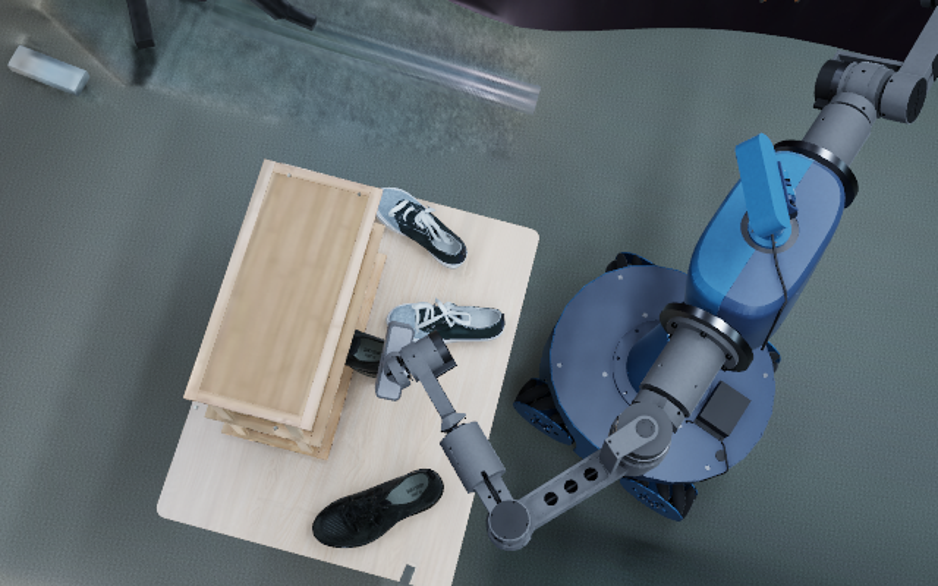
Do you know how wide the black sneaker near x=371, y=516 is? 0.1 m
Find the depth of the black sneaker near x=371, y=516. 2.0 m
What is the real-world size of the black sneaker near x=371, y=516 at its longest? 0.3 m
